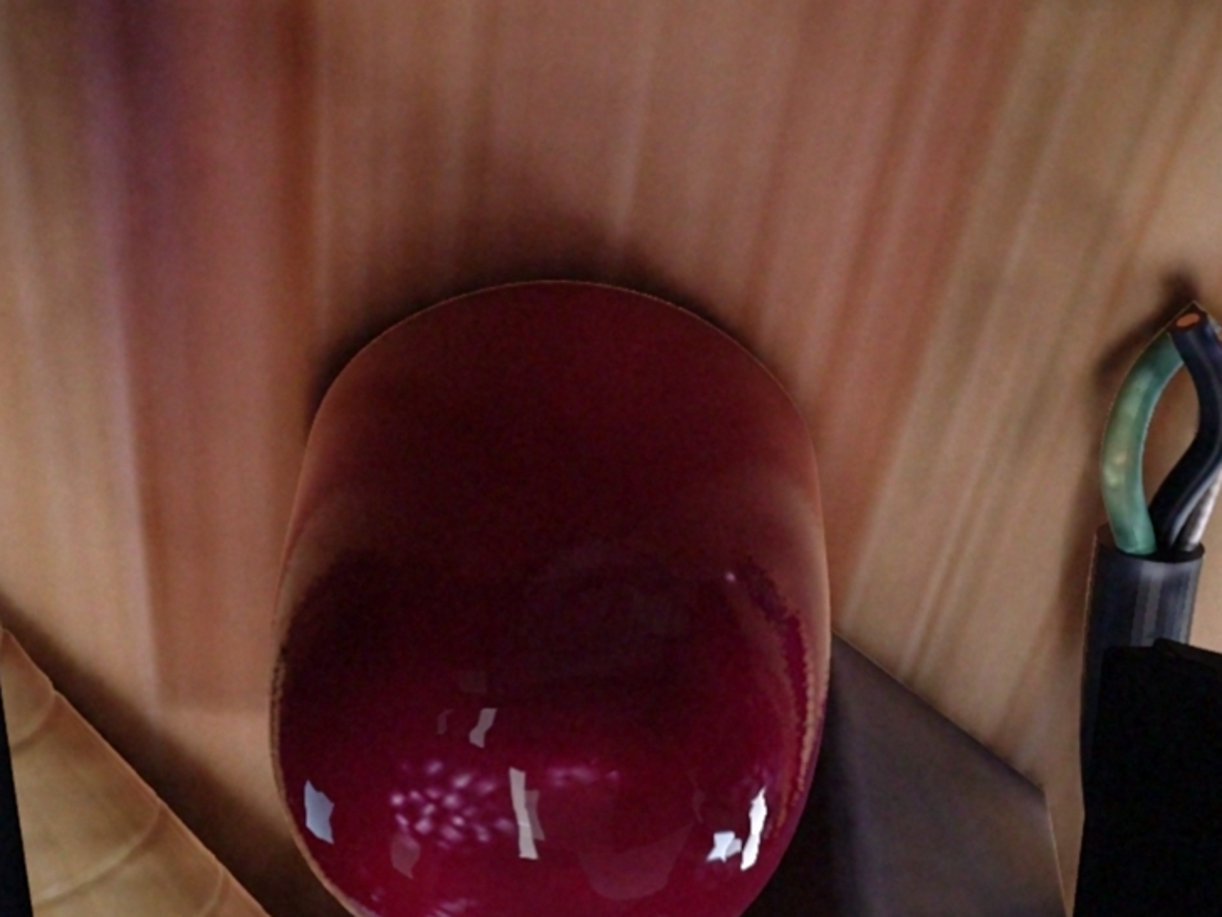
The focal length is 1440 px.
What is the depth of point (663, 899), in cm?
8.5
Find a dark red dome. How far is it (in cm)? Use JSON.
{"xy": [568, 770], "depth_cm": 8.0}
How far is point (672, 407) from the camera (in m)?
0.094
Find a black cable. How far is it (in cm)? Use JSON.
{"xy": [1133, 575], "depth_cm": 10.6}
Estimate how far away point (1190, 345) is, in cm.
9.9
